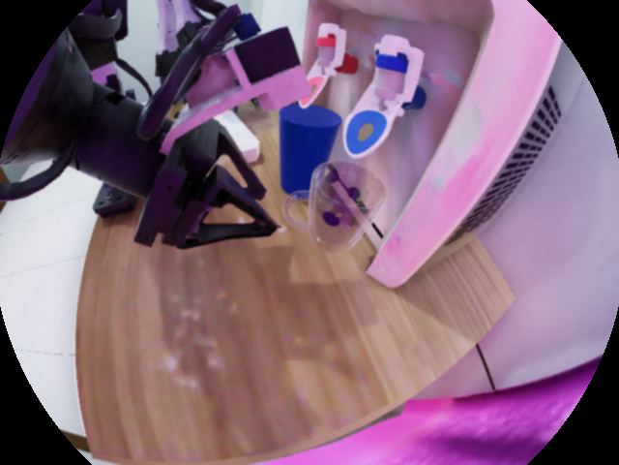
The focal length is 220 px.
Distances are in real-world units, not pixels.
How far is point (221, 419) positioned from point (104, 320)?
0.526ft

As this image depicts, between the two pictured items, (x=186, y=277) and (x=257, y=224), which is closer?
(x=257, y=224)

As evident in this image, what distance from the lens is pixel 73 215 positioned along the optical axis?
3.141 feet

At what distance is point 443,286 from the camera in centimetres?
23.9

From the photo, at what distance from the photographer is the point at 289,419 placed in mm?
135

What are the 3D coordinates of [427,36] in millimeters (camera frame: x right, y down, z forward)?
(89, -148, 101)

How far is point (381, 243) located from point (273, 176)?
18.4 centimetres

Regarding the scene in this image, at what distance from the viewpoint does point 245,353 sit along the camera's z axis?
6.60 inches

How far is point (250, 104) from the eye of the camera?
0.510m

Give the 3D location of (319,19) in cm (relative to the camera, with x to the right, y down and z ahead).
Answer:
(1.2, -25.2, 17.3)

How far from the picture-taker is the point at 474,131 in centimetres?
8.8

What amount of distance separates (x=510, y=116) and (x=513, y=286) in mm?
327

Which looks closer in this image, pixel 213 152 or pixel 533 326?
pixel 213 152

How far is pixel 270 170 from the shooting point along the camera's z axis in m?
0.327

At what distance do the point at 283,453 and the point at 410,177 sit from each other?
0.264 meters

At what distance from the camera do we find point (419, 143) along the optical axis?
15.6 centimetres

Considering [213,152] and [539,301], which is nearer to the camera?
[213,152]

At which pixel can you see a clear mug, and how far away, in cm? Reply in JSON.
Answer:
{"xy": [339, 195], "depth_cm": 25.4}
